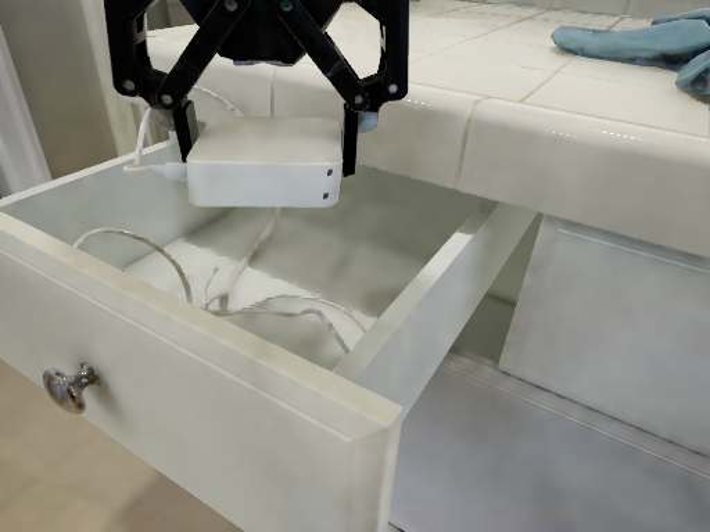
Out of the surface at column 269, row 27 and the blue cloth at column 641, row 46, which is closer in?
the surface at column 269, row 27
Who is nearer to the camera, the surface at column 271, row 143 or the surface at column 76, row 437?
the surface at column 271, row 143
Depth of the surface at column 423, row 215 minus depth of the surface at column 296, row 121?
approx. 0.262 meters
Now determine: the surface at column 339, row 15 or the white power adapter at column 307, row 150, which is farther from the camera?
the surface at column 339, row 15
